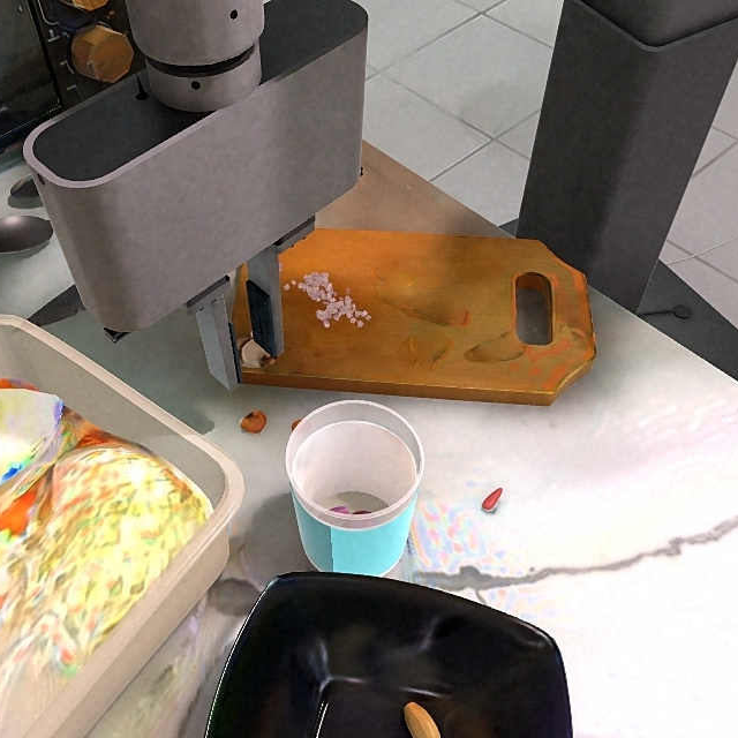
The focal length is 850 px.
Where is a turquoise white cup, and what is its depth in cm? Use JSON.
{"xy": [329, 447], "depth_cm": 45.7}
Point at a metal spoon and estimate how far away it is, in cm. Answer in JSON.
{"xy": [25, 228], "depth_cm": 65.0}
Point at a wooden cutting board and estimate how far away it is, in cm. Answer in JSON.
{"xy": [450, 355], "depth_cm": 53.6}
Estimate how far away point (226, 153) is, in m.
0.352
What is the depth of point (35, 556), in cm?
41.8
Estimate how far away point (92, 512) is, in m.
0.420
